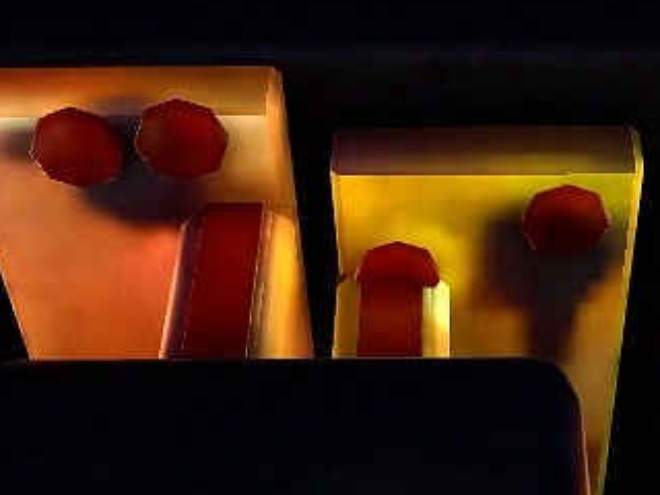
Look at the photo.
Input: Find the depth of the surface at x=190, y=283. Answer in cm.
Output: 10.1 centimetres
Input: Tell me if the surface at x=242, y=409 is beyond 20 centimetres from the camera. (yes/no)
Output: no
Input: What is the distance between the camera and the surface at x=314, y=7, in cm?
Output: 10.5 centimetres
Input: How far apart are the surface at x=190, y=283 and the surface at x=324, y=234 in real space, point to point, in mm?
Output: 16 millimetres
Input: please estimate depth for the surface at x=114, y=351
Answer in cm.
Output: 11.8 centimetres
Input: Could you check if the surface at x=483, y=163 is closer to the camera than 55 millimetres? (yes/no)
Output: no
